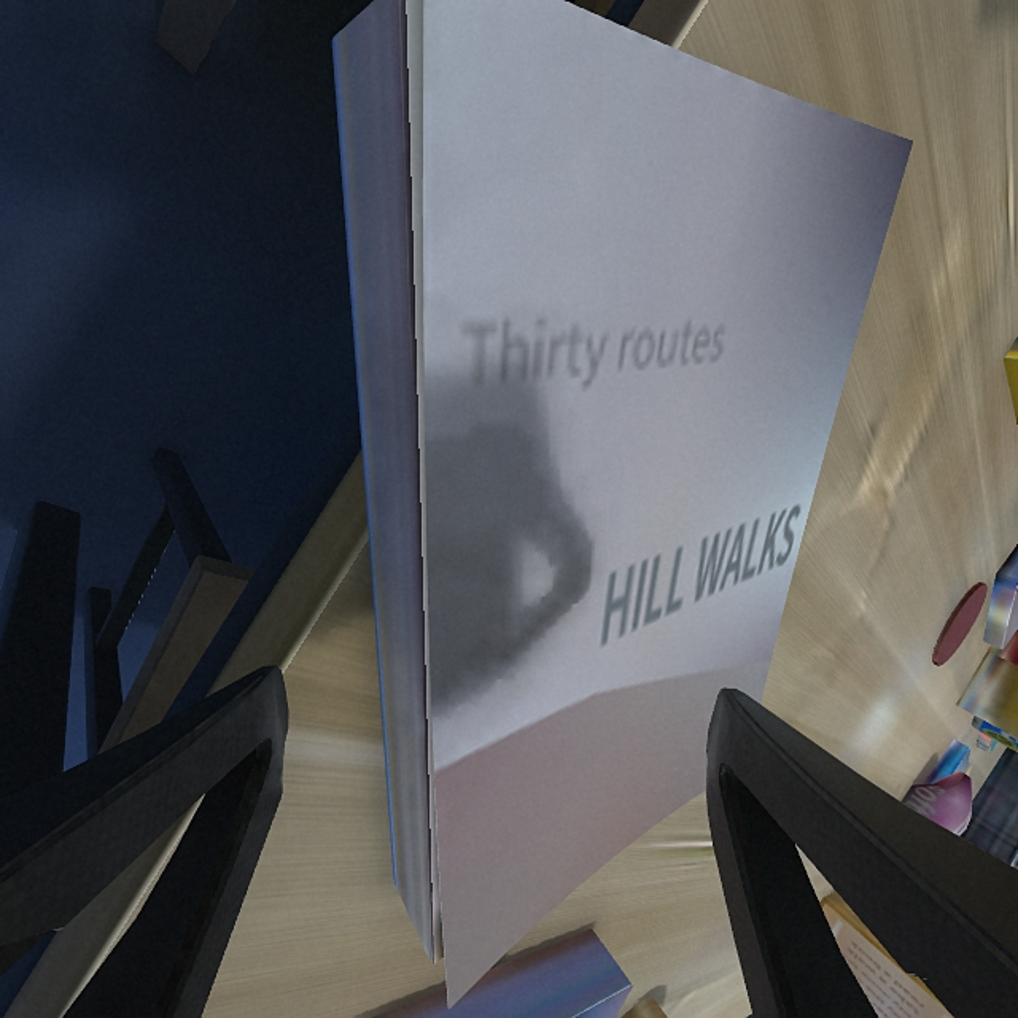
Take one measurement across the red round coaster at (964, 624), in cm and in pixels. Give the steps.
Actual size ≈ 8.9 cm
Opposite edges: (934, 664), (984, 582)
Size in the image = √((984 - 934)² + (664 - 582)²) = 96 px
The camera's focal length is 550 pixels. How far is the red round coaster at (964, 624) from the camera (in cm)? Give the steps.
Distance from the camera = focal length · actual size / size in the image = 550 · 8.9 / 96 = 51.0 cm
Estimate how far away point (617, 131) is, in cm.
8.9
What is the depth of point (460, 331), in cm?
8.5
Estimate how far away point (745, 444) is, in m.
0.150
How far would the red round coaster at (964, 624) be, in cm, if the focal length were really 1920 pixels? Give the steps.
Distance from the camera = focal length · actual size / size in the image = 1920 · 8.9 / 96 = 178.0 cm
